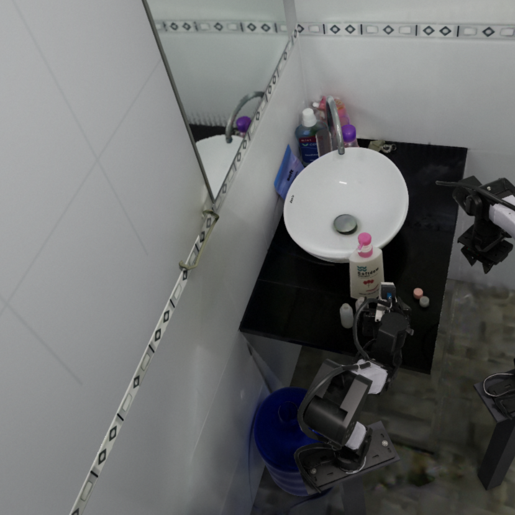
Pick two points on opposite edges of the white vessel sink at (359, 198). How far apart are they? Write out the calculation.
Actual size ≈ 36.1 cm
Opposite edges: (286, 228), (404, 180)
Size in pixels = √((404 − 286)² + (228 − 180)²) = 127 px
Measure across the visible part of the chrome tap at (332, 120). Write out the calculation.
Actual size ≈ 17.5 cm
Opposite edges: (328, 95), (339, 154)
Size in pixels = √((339 − 328)² + (154 − 95)²) = 60 px
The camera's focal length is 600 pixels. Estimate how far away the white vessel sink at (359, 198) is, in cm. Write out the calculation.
Distance = focal length × actual size / size in pixels = 600 × 36.1 / 127 = 170.6 cm
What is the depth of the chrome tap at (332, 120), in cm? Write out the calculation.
Distance = focal length × actual size / size in pixels = 600 × 17.5 / 60 = 175.0 cm
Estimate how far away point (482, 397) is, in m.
1.401
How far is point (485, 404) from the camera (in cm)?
139.5
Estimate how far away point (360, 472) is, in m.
1.360
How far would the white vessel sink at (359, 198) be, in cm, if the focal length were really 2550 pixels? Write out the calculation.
Distance = focal length × actual size / size in pixels = 2550 × 36.1 / 127 = 724.8 cm
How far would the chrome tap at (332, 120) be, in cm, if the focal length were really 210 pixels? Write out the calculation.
Distance = focal length × actual size / size in pixels = 210 × 17.5 / 60 = 61.2 cm
